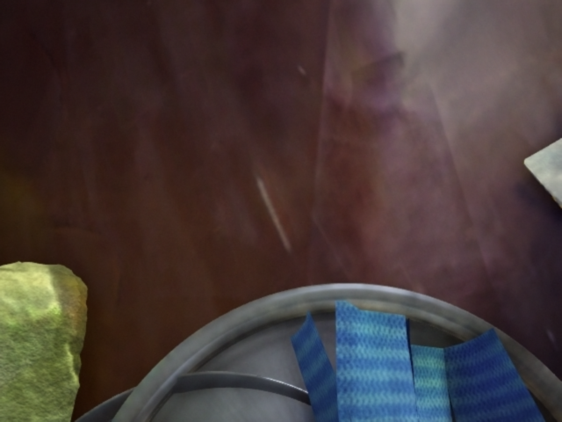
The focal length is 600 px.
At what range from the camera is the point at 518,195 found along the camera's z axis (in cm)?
32.9

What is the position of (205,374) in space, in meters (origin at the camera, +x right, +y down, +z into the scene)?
(-0.026, 0.057, 0.211)

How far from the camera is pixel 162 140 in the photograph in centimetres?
34.3

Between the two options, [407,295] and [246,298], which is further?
[246,298]

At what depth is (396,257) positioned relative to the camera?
0.315 meters

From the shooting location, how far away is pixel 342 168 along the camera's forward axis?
33.6 cm

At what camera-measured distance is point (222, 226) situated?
322 millimetres

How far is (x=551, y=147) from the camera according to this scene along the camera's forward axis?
1.088ft

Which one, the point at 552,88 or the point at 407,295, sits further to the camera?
the point at 552,88

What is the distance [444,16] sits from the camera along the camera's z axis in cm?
37.9

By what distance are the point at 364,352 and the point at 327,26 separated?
254 mm

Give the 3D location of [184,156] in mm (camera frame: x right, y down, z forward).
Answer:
(-54, -31, 339)

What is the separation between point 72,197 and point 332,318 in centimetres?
17.5

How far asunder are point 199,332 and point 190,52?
0.685 feet

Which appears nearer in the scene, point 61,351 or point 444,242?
point 61,351

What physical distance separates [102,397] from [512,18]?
32.5cm

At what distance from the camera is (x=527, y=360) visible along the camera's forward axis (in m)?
0.221
